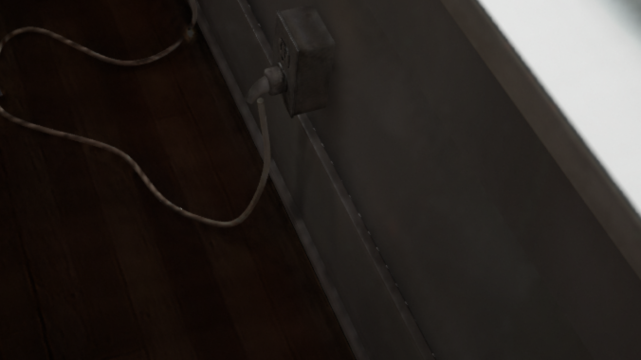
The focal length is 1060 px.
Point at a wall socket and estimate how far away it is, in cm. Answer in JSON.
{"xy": [313, 50], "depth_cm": 111.2}
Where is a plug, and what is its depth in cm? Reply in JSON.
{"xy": [271, 85], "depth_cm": 115.6}
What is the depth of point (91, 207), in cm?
134.9
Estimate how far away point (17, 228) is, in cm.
131.8
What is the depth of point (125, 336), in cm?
122.3
